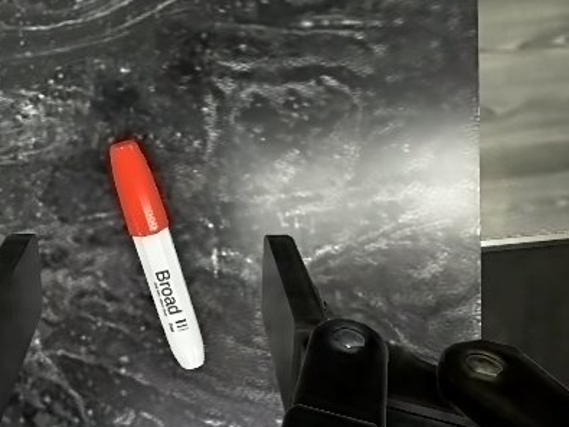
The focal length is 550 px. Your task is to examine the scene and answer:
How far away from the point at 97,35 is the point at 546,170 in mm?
1331

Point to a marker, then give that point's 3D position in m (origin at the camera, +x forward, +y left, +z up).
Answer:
(173,300), at (0.308, 0.062, -0.048)

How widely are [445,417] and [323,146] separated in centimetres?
22.2

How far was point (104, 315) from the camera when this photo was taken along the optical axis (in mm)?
323

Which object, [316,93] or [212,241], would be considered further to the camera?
[212,241]

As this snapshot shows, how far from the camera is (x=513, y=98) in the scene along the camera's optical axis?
1.33m

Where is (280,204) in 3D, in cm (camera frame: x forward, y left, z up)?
(31.1, 0.4, 0.6)

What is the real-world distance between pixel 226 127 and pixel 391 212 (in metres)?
0.10

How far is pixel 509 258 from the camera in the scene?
1479mm

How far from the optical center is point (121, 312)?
32.4 cm

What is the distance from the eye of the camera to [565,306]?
154.5 centimetres

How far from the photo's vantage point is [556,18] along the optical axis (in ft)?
4.19

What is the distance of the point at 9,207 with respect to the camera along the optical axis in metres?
0.29

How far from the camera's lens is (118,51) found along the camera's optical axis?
26.9 centimetres

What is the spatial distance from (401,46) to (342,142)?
5.7cm

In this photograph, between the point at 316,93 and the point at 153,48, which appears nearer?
the point at 153,48

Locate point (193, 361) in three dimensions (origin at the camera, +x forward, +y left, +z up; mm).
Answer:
(326, 53, -83)
